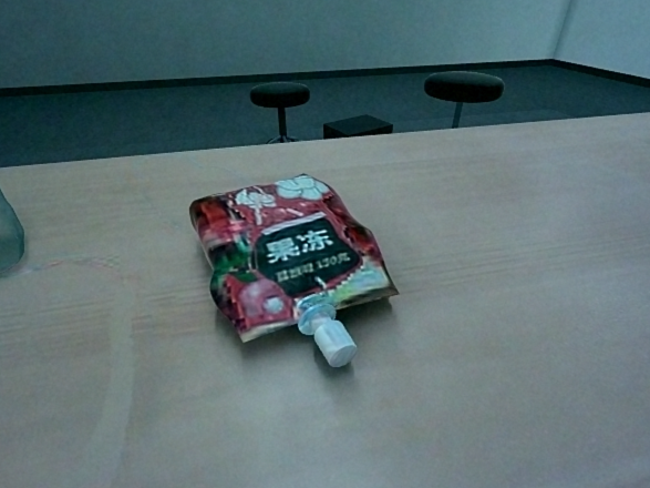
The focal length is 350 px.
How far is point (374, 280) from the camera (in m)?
0.18
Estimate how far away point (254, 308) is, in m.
0.17
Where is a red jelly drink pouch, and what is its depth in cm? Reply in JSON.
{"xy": [253, 235], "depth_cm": 19.2}
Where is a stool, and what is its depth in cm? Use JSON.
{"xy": [485, 85], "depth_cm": 140.2}
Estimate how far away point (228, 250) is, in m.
0.19
